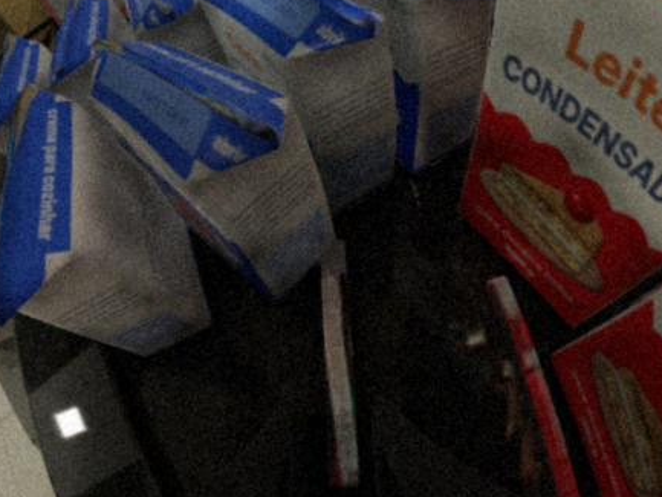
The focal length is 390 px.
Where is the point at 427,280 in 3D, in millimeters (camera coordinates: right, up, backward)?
(36, -11, -139)

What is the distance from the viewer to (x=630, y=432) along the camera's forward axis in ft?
0.242

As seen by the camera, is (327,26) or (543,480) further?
(543,480)

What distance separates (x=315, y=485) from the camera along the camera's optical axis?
113 mm

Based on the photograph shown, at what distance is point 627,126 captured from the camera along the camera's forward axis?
0.060 meters

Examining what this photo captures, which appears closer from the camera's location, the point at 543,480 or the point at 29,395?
the point at 543,480

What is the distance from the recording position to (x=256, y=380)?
0.434 feet

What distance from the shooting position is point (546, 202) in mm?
97

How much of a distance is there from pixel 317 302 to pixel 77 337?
0.108 meters

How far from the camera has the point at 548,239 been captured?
10.6 centimetres

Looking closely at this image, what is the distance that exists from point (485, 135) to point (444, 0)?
0.136 ft

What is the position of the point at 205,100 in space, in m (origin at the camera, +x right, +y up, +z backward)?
(-0.025, 0.030, -0.071)

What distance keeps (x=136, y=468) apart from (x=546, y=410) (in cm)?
15.0

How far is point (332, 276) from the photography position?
14.2cm

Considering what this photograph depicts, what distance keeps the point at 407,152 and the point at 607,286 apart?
0.089m

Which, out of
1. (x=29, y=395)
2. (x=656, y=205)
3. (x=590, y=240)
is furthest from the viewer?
(x=29, y=395)

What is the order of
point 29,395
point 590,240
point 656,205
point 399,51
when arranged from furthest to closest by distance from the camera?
point 29,395 → point 399,51 → point 590,240 → point 656,205

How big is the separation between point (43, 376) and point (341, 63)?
17.6cm

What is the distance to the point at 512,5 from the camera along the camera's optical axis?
2.56 inches

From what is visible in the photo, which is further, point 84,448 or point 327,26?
point 84,448

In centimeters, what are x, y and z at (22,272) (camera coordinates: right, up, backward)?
(-6.8, -0.3, -6.6)

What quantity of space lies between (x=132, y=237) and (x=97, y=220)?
0.054 ft

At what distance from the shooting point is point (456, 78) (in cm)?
12.1
